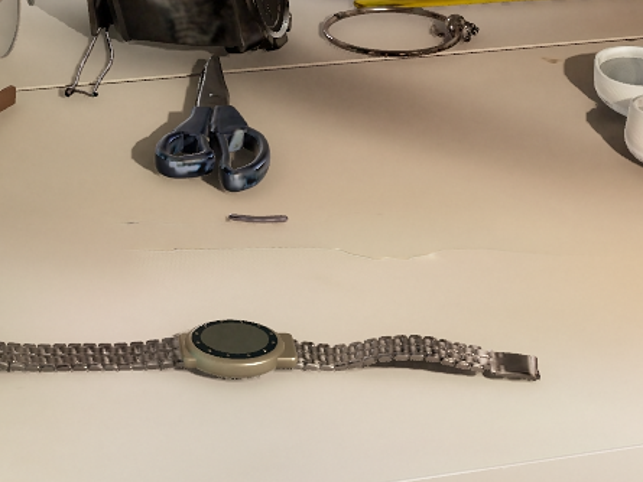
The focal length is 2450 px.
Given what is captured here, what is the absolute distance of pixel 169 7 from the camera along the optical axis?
1.099m

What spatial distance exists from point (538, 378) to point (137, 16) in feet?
1.137

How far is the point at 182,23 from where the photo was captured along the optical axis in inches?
43.31

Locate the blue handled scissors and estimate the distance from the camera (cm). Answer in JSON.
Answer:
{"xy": [201, 136], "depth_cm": 100.2}

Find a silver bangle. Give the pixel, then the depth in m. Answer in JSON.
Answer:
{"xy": [465, 28], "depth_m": 1.153}

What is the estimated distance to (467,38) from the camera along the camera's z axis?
1.153 m

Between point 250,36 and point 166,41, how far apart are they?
38 mm

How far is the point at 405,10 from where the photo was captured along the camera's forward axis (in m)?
1.181

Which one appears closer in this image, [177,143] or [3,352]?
[3,352]

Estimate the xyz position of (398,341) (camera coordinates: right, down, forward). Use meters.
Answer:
(0.026, 0.035, 0.846)

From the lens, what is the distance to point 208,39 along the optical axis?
110.1 centimetres

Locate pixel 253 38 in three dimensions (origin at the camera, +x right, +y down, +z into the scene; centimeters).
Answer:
(-3.1, -9.2, 110.4)

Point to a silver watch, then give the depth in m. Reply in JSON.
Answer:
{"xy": [226, 357], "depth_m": 0.826}

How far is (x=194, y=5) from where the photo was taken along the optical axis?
1.096 meters

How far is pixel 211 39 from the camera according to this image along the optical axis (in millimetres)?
1100

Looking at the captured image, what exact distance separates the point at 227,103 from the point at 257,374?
0.244 metres

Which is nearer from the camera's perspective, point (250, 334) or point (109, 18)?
point (250, 334)

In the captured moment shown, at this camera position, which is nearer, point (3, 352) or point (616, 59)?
point (3, 352)

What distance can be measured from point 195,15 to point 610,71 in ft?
0.622

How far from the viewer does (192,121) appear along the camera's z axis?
101.6cm
